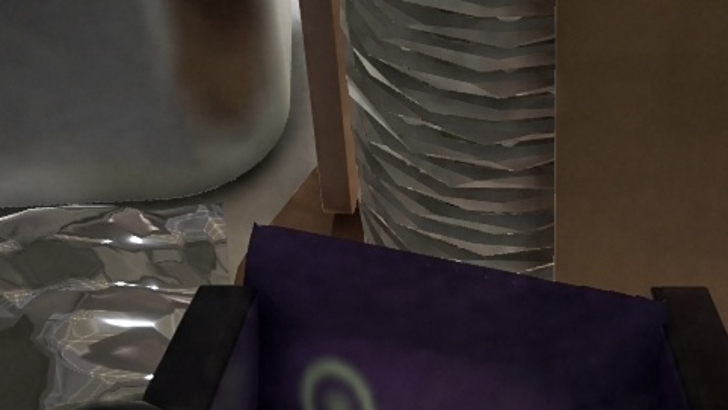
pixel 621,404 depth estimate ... 0.17 m
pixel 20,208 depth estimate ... 0.48 m
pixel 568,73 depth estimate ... 0.29 m
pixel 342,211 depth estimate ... 0.42 m
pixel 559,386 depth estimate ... 0.17 m
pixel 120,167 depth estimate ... 0.46 m
